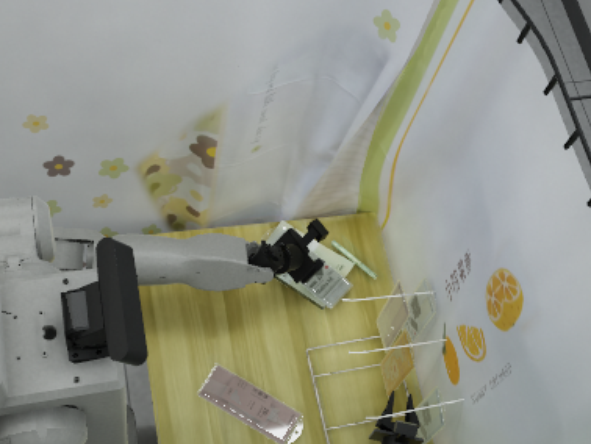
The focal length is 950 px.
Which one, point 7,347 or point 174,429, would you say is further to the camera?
point 174,429

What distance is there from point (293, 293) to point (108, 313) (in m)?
1.022

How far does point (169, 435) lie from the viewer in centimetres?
206.5

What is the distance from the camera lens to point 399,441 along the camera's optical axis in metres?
1.919

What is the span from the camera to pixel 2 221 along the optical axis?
1.469 m

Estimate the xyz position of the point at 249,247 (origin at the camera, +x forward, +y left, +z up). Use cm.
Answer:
(202.2, 9.7, -5.4)

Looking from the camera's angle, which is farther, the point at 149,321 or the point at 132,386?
the point at 132,386

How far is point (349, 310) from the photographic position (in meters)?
2.256

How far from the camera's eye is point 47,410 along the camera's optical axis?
1342 millimetres

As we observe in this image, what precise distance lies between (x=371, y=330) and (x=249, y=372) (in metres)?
0.307

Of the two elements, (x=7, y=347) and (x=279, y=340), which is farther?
(x=279, y=340)

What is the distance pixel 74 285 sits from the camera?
137.4 cm

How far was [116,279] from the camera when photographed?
50.12 inches

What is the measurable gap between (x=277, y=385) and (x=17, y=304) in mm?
908

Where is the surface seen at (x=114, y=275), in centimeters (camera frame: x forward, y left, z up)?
(127.6, 24.0, -7.2)

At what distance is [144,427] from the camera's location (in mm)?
2804

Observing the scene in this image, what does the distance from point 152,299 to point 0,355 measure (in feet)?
3.112
